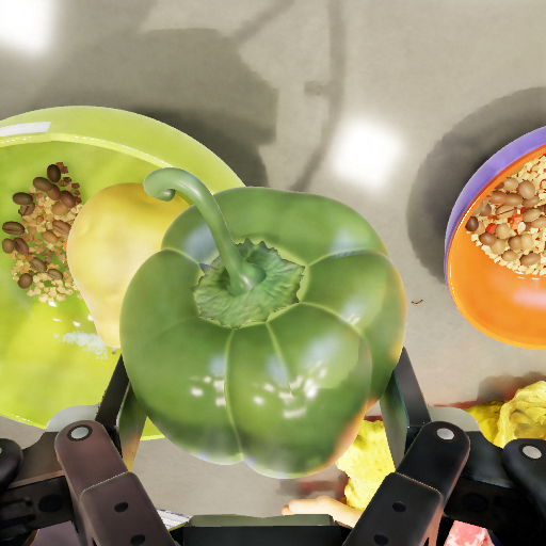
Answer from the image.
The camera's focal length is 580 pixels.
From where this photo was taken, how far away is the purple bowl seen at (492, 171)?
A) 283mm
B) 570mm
A) 283mm

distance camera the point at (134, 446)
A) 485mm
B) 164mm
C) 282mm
B) 164mm

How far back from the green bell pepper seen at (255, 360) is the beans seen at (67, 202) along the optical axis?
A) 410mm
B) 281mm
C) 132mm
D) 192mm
D) 192mm

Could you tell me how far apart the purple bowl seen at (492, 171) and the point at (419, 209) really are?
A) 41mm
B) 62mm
B) 62mm

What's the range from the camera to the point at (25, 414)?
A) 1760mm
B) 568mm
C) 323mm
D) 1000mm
C) 323mm

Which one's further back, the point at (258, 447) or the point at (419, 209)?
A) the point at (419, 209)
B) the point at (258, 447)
A) the point at (419, 209)

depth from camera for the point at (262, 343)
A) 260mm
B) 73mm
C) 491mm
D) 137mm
D) 137mm

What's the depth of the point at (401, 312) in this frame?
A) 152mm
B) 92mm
A) 152mm

